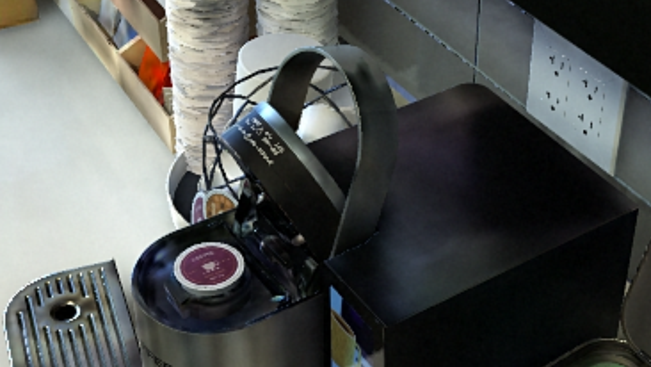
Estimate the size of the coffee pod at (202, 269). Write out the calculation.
True size ≈ 5.0 cm
Opposite edges: (174, 269), (243, 269)
Size in the image = 243 − 174 = 69 px
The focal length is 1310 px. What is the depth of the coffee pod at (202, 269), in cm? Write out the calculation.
Distance = focal length × true size ÷ size in the image = 1310 × 5.0 ÷ 69 = 94.9 cm
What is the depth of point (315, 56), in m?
0.963
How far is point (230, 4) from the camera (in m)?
1.362
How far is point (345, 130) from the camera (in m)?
1.043
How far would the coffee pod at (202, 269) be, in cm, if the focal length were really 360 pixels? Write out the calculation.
Distance = focal length × true size ÷ size in the image = 360 × 5.0 ÷ 69 = 26.1 cm
